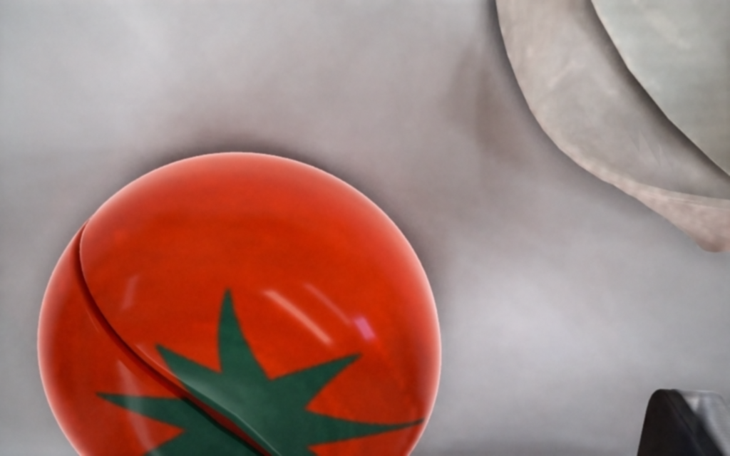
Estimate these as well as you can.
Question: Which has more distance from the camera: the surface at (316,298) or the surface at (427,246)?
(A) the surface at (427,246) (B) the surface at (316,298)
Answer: (A)

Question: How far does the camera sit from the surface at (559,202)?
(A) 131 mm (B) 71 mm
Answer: (A)

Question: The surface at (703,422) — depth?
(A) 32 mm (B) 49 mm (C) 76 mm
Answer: (C)

